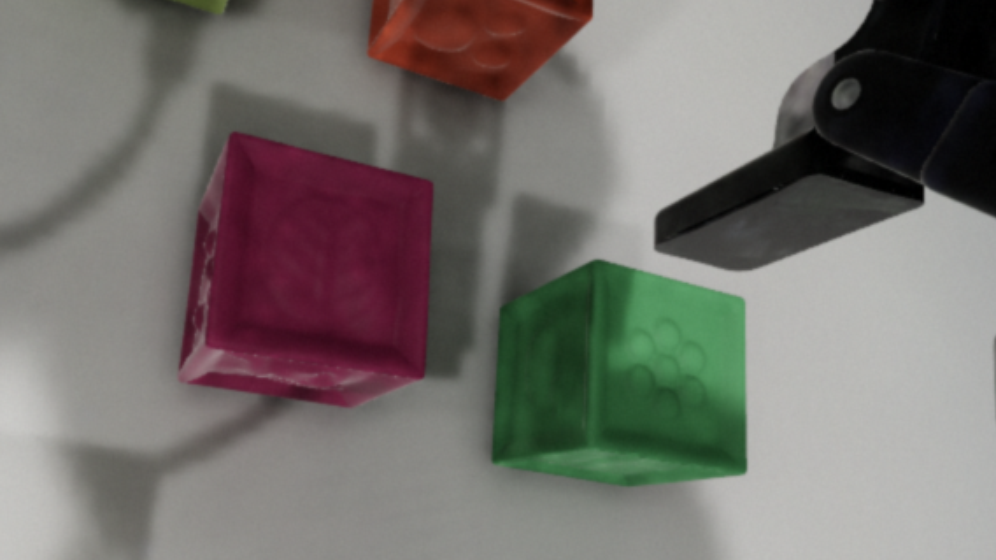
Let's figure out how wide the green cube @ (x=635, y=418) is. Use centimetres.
7.4 centimeters
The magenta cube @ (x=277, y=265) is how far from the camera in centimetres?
20.6 centimeters
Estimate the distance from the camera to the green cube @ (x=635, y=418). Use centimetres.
23.7 centimeters
